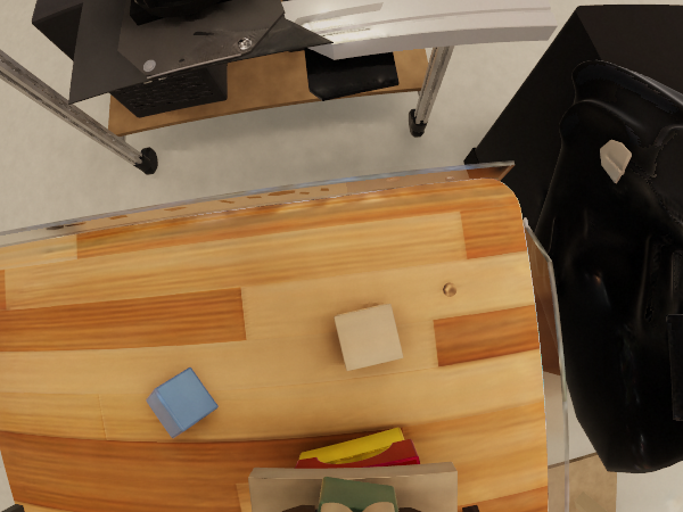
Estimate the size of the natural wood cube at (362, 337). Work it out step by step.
Real span ~ 2.9 cm
Endpoints: (340, 343), (397, 330)
Span in pixels = sqrt((397 - 340)**2 + (343 - 330)**2) = 58 px
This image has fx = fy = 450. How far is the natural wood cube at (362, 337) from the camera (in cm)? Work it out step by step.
Depth = focal length * real span / span in pixels = 450 * 2.9 / 58 = 22.5 cm
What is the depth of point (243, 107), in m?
0.65
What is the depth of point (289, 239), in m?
0.26
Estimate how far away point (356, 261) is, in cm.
25.5
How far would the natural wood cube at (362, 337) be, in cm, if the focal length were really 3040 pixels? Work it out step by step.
Depth = focal length * real span / span in pixels = 3040 * 2.9 / 58 = 152.0 cm
